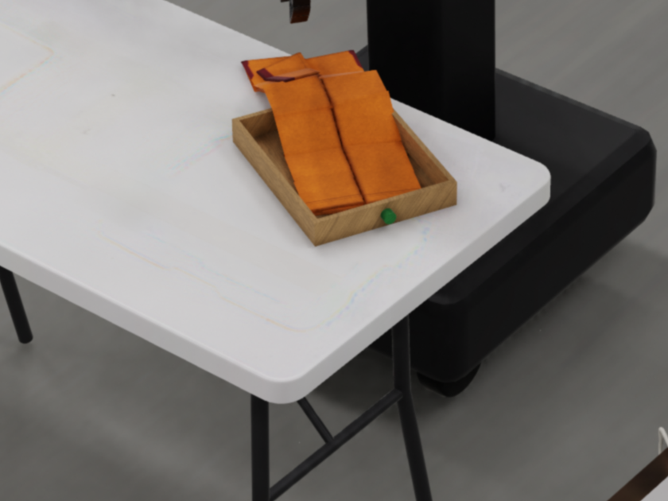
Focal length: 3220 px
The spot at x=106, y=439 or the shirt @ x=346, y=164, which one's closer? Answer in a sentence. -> Of the shirt @ x=346, y=164 and the spot at x=106, y=439, the shallower in depth is the shirt @ x=346, y=164.
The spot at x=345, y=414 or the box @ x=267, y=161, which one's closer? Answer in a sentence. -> Of the box @ x=267, y=161 and the spot at x=345, y=414, the shallower in depth is the box @ x=267, y=161.
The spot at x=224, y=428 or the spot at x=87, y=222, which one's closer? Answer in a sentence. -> Of the spot at x=87, y=222 and the spot at x=224, y=428, the shallower in depth is the spot at x=87, y=222.
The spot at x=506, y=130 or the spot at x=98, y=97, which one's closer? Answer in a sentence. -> Of the spot at x=98, y=97 and the spot at x=506, y=130, the shallower in depth is the spot at x=98, y=97.
